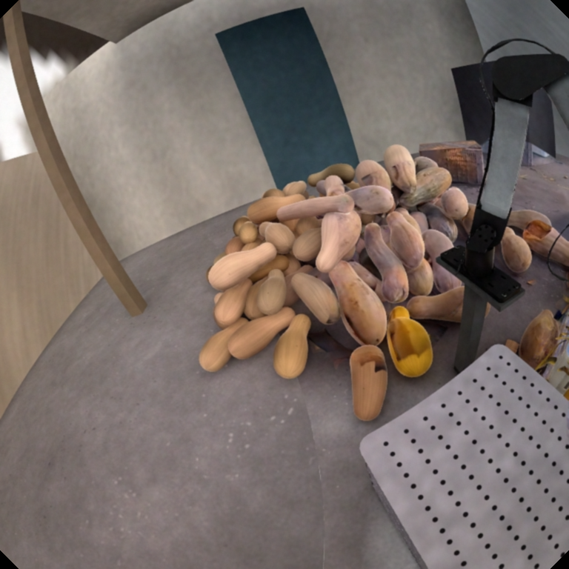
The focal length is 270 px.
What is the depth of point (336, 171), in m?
1.414
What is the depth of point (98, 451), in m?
0.751
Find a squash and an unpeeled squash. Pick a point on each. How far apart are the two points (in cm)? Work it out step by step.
Squash: pixel (373, 383), depth ≈ 62.5 cm
Unpeeled squash: pixel (357, 310), depth ≈ 78.4 cm
Difference in the image plane ≈ 17.2 cm
Depth difference = 78.4 − 62.5 = 15.9 cm
Distance = √(difference in the image plane² + depth difference²) = √(17.2² + 15.9²) = 23.4 cm
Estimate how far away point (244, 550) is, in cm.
41.7
